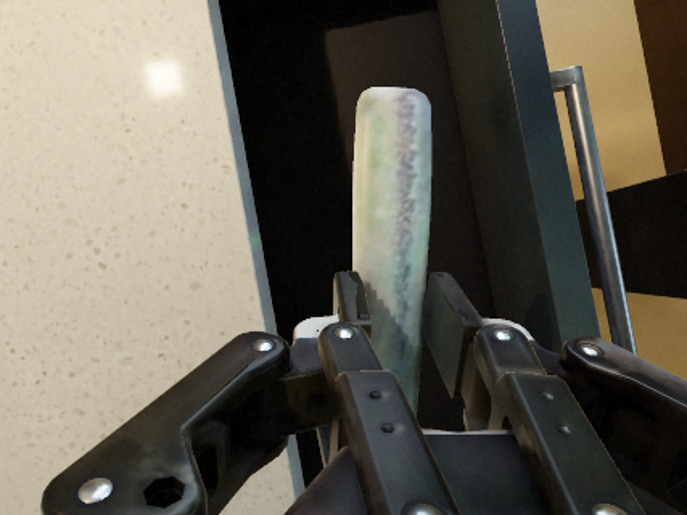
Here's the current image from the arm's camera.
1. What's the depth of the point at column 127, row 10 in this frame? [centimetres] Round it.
28 cm
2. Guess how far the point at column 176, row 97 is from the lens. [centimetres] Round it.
27 cm
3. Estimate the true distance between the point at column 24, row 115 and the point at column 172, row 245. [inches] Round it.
4 in
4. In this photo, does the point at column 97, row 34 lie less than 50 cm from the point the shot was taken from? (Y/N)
Y
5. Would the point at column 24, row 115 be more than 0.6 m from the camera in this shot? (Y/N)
N
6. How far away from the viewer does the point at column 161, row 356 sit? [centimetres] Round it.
27 cm
